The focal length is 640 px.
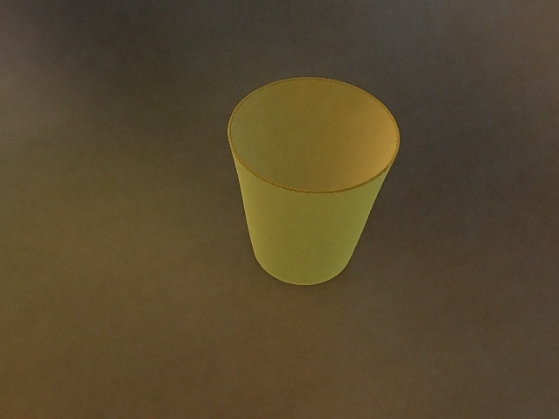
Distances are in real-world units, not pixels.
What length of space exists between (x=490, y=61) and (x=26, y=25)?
0.34 meters

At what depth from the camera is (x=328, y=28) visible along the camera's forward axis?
0.49 metres

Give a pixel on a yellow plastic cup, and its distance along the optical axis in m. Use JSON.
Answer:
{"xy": [298, 211], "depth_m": 0.277}

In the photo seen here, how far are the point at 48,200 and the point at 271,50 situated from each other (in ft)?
0.65

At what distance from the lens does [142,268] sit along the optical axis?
0.34 meters

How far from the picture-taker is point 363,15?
19.98 inches

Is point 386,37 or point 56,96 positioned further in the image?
point 386,37

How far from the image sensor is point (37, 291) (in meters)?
0.33

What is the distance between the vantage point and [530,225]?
36.8 centimetres

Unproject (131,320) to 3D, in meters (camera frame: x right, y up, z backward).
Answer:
(-0.074, -0.056, -0.316)

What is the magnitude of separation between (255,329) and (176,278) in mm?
52

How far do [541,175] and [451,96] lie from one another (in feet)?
0.28

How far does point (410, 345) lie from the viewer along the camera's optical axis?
31.3 cm

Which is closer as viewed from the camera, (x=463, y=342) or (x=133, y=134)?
(x=463, y=342)

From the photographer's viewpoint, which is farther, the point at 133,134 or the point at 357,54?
the point at 357,54

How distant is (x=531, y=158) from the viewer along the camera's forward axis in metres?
0.41

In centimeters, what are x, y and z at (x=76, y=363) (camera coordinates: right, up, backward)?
(-9.7, -7.3, -29.9)

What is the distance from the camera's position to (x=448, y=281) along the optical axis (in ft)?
1.11
